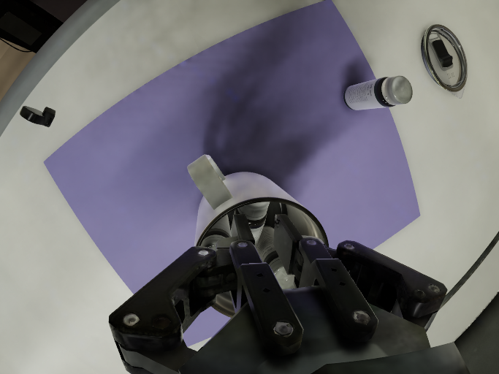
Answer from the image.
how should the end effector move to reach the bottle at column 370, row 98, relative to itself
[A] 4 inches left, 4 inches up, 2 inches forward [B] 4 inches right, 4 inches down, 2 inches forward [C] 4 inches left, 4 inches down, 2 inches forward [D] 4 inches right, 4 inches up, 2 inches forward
D
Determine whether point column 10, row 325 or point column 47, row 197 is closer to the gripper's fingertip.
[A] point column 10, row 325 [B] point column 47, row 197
B
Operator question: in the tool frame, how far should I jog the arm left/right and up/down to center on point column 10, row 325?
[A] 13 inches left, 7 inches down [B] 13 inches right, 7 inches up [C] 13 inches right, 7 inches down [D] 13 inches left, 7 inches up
A
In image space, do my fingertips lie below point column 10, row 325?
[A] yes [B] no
B
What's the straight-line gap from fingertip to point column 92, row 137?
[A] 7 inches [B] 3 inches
A
